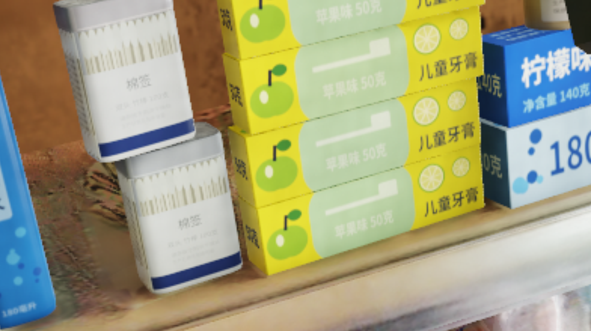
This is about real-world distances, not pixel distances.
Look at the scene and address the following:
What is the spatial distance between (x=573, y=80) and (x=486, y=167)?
7.2 centimetres

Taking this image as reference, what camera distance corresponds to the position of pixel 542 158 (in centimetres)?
61.8

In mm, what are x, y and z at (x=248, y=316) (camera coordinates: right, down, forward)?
(-25, 80, 534)

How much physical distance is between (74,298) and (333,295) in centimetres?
15.1

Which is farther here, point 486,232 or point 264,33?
point 486,232

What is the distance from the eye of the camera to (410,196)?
23.65 inches

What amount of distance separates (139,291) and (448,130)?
20.1 centimetres

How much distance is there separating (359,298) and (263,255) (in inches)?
2.33

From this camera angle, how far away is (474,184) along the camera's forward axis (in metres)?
0.618

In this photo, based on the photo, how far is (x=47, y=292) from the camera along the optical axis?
0.557 metres

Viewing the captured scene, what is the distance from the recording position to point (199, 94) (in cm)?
92.6

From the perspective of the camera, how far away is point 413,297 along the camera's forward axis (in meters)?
0.565

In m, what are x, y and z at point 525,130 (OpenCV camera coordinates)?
(0.133, -0.020, 0.607)

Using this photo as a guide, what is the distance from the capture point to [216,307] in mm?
546

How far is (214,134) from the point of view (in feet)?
1.833
